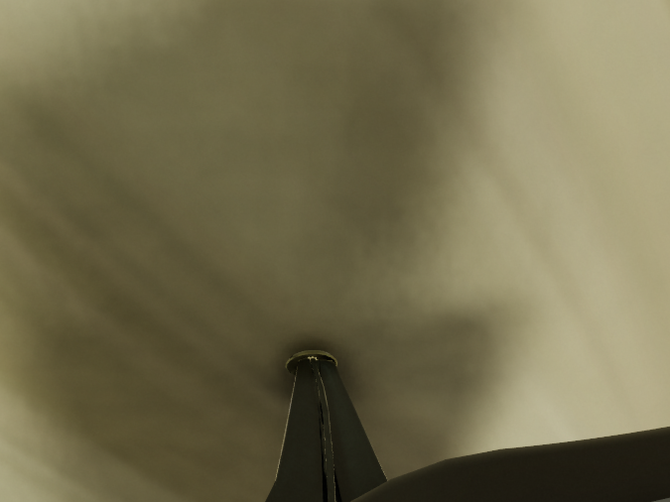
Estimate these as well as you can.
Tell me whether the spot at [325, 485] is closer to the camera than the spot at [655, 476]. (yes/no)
No
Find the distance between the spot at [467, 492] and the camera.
17 millimeters
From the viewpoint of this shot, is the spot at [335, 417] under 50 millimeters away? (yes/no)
No
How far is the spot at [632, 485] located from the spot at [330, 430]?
90 millimeters
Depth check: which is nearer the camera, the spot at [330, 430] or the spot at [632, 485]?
The spot at [632, 485]
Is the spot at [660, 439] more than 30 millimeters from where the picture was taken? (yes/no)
No
